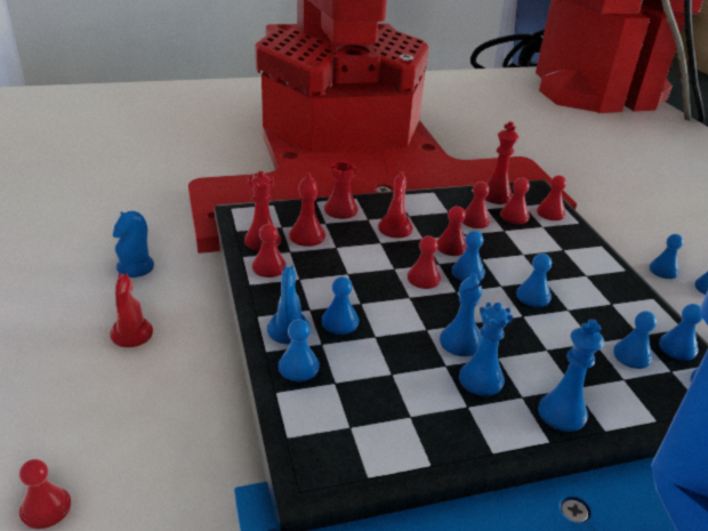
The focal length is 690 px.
> In this picture, how far from the camera is the spot at pixel 629,337?
[A] 41.4 centimeters
[B] 26.5 centimeters
B
> How far back from the lens is the blue pawn at 538,291?
[A] 29.2 centimeters
[B] 14.6 centimeters
[C] 58.4 centimeters
[D] 7.3 centimeters
A
> Give the depth of the red rook at 332,208 relative to the camera.
[A] 7.7 centimeters
[B] 16.2 centimeters
[C] 34.4 centimeters
C
> which is nearer, the spot at pixel 218,90 or the blue chessman at 483,384
[A] the spot at pixel 218,90
[B] the blue chessman at 483,384
B
